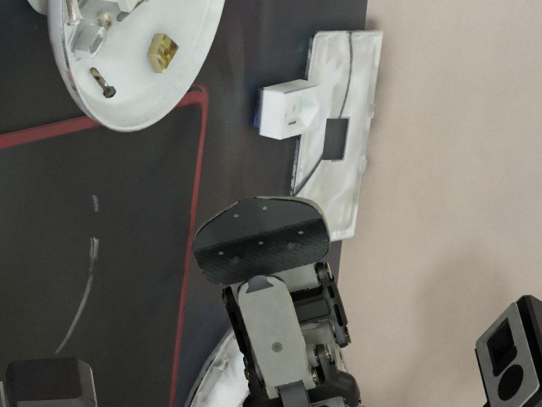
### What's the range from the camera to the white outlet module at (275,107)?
115.8 cm

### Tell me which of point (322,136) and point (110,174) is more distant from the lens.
Point (322,136)

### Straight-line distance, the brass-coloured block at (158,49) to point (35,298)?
12.6 cm

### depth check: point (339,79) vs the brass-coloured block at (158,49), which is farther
Point (339,79)

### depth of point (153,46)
98.2 cm

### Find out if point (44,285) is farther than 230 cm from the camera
No

